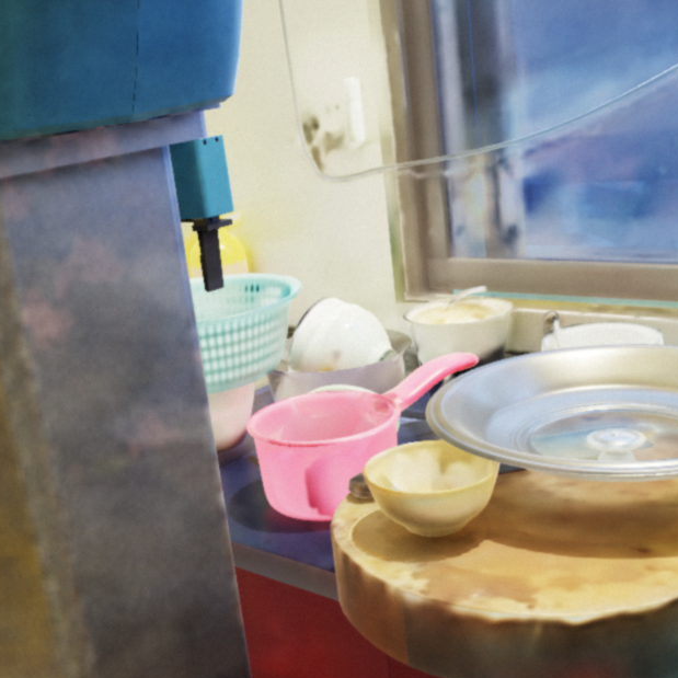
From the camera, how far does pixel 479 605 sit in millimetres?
778

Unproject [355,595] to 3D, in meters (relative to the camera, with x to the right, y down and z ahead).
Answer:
(0.014, 0.219, 0.873)

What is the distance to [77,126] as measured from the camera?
17.16 inches

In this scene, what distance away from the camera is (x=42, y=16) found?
400 mm

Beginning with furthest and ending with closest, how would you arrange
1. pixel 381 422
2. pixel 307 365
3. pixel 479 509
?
pixel 307 365
pixel 381 422
pixel 479 509

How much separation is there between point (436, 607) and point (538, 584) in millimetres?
80

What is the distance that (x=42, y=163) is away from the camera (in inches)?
17.79

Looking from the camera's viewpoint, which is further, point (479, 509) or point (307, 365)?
point (307, 365)

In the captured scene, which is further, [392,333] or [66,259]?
[392,333]

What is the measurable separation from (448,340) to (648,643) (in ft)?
2.063

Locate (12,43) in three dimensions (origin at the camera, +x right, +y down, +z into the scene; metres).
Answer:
(-0.128, -0.116, 0.396)

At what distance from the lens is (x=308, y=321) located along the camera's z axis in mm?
1456

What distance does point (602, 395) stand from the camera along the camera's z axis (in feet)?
3.588

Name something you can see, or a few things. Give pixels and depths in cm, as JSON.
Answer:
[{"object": "pink plastic water scoop", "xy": [298, 464], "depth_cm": 108.6}, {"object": "silver steel wok lid", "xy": [526, 420], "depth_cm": 105.8}, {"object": "small cream bowl", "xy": [404, 472], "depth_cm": 94.6}]

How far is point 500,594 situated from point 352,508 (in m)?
0.207

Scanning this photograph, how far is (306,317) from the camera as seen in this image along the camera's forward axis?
1.460 meters

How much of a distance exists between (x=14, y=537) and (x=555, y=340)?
879 millimetres

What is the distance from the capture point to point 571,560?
83.2cm
